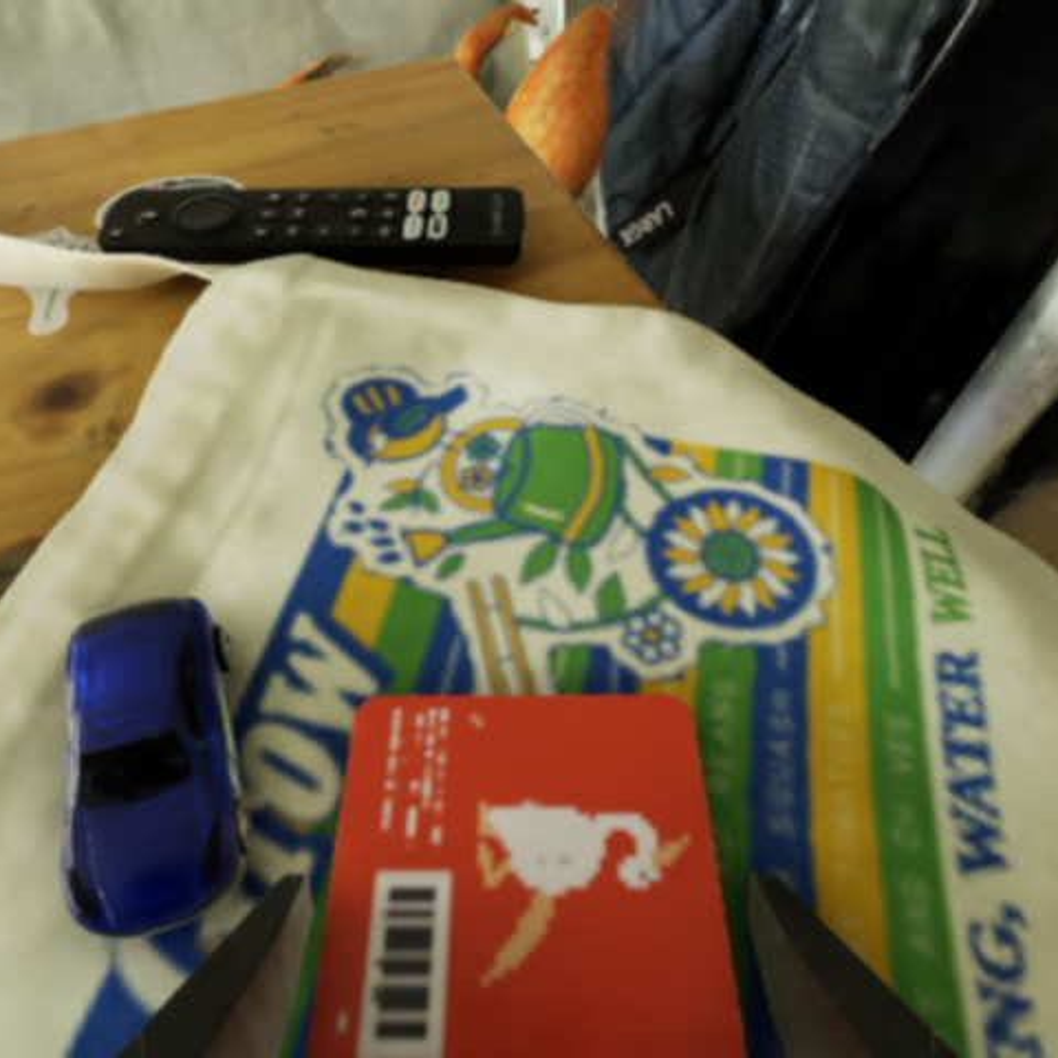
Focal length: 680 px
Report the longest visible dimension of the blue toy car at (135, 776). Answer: 6.6 centimeters
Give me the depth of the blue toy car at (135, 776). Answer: 13.3 centimeters
